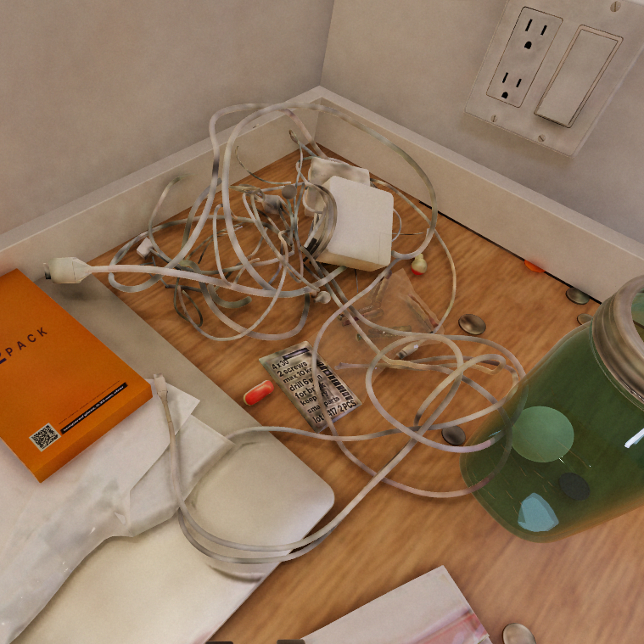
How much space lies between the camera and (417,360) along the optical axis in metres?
0.417

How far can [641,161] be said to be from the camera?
0.469m

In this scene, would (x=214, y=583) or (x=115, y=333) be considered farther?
(x=115, y=333)

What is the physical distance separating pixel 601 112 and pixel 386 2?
0.221m

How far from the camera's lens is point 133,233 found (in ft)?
1.524

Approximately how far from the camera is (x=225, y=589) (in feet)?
0.869

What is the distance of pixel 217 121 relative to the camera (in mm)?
505

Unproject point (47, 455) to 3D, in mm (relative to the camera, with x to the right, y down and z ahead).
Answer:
(-174, 84, 271)

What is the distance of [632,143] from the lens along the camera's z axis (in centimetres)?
46.6

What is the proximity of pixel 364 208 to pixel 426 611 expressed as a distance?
0.333m

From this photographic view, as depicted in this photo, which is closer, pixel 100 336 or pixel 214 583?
pixel 214 583

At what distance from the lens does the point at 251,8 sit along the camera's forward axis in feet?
1.531

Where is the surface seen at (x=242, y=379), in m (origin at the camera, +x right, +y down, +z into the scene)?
(-0.068, 0.049, 0.384)

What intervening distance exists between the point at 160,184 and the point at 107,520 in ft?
1.042

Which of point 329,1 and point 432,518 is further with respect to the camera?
point 329,1

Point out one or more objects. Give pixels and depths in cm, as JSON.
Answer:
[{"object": "green glass jar", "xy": [641, 428], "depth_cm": 24.8}, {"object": "tangled white cables", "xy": [75, 271], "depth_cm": 36.2}, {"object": "white square adapter", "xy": [365, 242], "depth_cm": 46.6}, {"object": "white wall plate", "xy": [543, 45], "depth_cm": 46.2}, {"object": "orange rectangular case", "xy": [21, 336], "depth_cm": 32.8}]

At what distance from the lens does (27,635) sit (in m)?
0.224

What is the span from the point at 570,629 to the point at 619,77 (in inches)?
15.88
